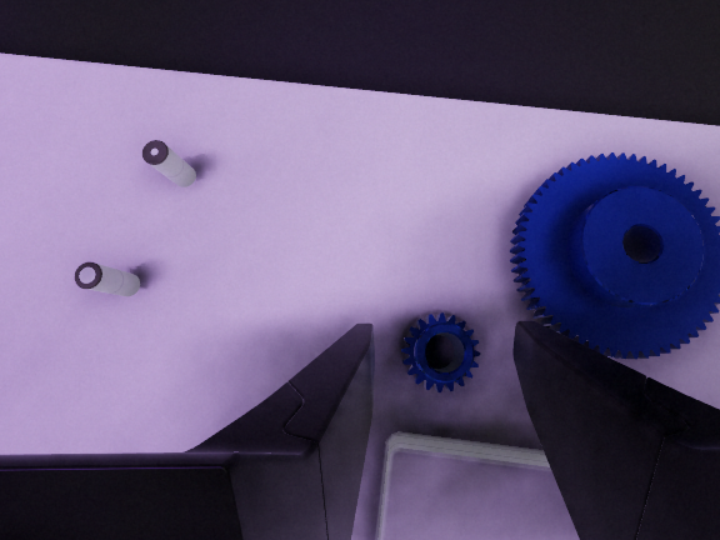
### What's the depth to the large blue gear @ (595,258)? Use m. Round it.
About 0.11 m.

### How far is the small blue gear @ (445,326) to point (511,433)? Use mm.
About 43 mm.

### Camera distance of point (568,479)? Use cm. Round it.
About 8 cm.

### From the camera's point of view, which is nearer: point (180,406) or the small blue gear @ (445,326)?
The small blue gear @ (445,326).

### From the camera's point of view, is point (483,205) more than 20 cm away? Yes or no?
No.

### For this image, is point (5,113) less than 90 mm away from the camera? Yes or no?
No.

